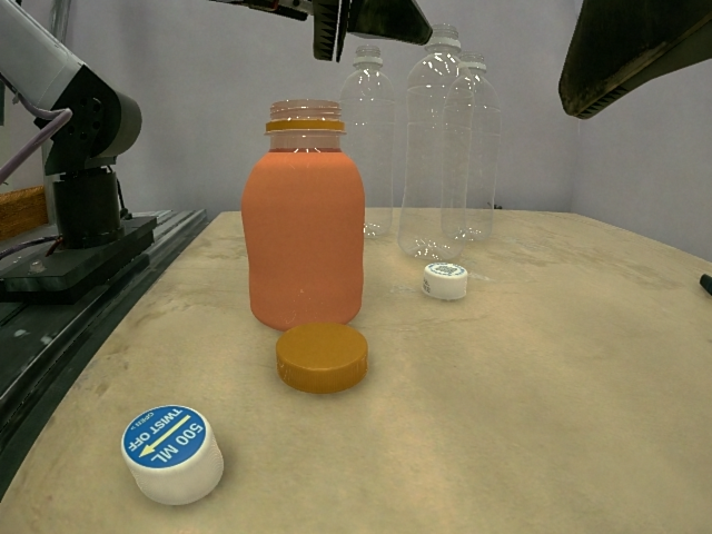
[request] checking depth order, the orange bottle cap at column 319, row 344 or the white bottle cap at column 438, row 287 nearer the camera?
[reply] the orange bottle cap
[request] Where along the depth axis is pixel column 702, row 330, counting from the camera?
[reply] 15.5 cm
[request] How far into the scene is the clear bottle at column 446, row 76, counting from the camera?
[reply] 23.4 cm
[request] Camera-to-pixel column 413, row 382 range?
[reply] 13.7 cm
[request] Need depth of pixel column 654, row 288 from the camera.
[reply] 23.2 cm
[request] Is pixel column 522, row 121 more in the foreground than pixel column 577, row 110? Write 1 for yes and 0 for no.
[reply] 0
[request] Under 30 cm from the camera, pixel column 394, row 389? Write 1 for yes and 0 for no.
[reply] 1
